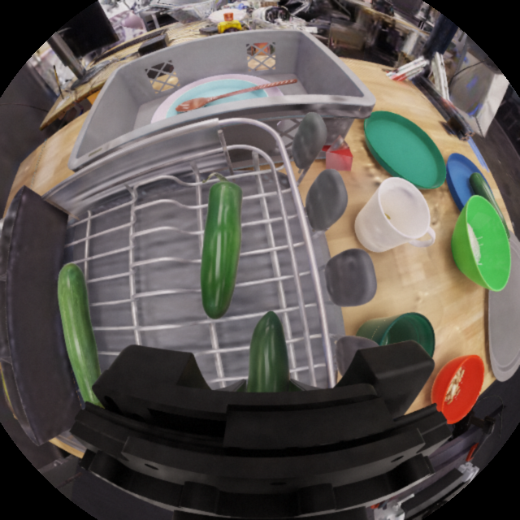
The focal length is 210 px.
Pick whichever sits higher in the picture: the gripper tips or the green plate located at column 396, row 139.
the green plate located at column 396, row 139
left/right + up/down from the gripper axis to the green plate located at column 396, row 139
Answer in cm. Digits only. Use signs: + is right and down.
25.4, -25.9
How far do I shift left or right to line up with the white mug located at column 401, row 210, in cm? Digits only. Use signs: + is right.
17.8
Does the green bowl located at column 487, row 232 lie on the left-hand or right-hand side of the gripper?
right
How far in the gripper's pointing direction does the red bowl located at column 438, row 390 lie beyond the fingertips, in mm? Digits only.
16
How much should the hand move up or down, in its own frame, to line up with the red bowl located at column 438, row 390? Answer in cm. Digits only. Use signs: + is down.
9.9
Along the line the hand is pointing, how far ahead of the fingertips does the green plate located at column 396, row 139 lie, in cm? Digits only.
25.2
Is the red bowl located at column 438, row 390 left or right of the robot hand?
right
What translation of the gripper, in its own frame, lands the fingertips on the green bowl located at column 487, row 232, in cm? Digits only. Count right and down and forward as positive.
41.4, -10.9, 13.0
